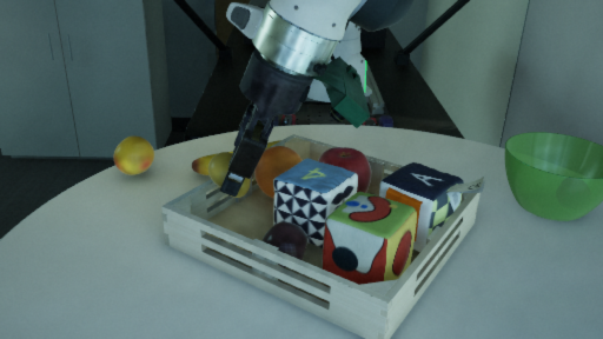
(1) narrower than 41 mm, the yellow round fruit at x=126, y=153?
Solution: no
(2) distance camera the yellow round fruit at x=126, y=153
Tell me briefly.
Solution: It's about 812 mm away.
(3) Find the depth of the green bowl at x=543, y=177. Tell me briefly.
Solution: The camera is 708 mm from the green bowl at x=543, y=177.
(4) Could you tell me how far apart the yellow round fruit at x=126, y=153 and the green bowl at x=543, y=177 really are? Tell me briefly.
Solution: ~579 mm
